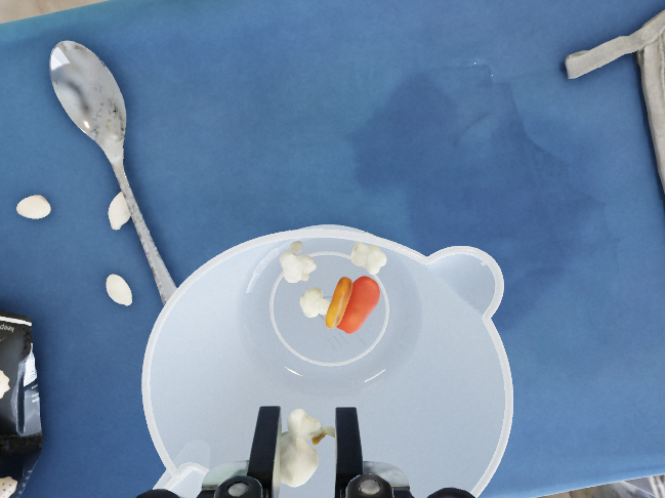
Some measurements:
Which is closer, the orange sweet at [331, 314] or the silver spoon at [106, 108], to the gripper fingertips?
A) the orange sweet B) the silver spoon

A) the orange sweet

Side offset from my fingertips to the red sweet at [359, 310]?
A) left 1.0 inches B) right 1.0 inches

B) right 1.0 inches

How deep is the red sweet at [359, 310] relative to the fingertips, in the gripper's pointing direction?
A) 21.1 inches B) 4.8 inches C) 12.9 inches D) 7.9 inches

B) 4.8 inches

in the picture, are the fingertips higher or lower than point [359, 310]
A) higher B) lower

B) lower

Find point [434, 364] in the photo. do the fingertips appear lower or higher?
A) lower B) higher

A) lower

